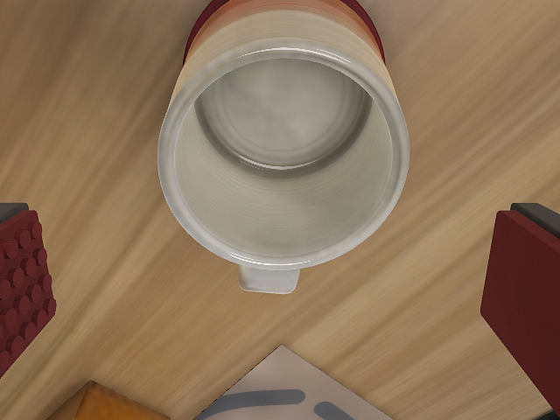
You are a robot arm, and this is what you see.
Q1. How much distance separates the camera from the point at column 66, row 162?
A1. 219 mm, roughly.

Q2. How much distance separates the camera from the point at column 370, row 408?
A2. 316 mm, roughly.

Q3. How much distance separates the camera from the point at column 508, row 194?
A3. 227 mm, roughly.

